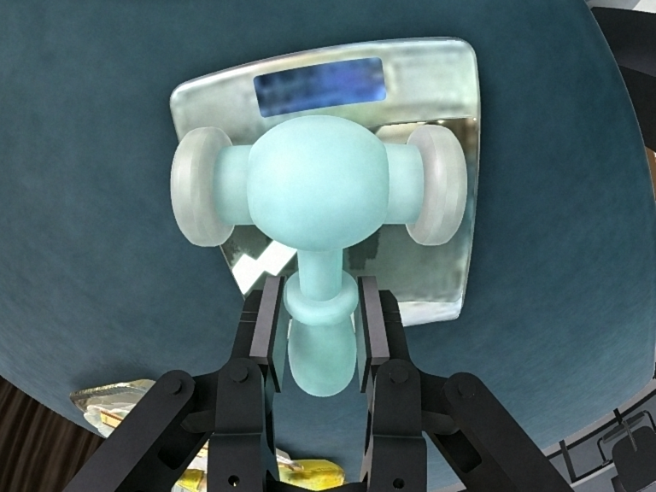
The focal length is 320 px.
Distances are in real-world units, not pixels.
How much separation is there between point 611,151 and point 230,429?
0.193 m

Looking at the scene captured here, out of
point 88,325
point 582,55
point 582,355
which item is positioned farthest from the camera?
point 582,355

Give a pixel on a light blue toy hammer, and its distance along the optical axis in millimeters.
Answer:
[318, 184], 67 millimeters

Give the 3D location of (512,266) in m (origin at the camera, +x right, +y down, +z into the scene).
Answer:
(0.100, 0.011, 0.154)

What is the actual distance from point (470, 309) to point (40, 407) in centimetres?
76.6

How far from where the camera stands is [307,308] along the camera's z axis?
102mm

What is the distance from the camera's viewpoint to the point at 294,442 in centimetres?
30.1

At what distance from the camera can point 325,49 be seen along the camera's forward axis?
87 mm

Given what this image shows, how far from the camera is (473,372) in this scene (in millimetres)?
219

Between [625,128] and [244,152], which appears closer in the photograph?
[244,152]

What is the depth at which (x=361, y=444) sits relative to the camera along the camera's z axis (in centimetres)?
30.7

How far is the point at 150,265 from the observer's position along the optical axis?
0.153 metres

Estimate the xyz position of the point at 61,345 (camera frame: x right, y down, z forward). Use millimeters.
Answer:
(-238, 89, 211)

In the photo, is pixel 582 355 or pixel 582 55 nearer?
pixel 582 55

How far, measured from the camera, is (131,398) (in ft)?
0.834

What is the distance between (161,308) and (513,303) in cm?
21.3

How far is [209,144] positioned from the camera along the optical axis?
0.072 m

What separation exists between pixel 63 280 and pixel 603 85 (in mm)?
318
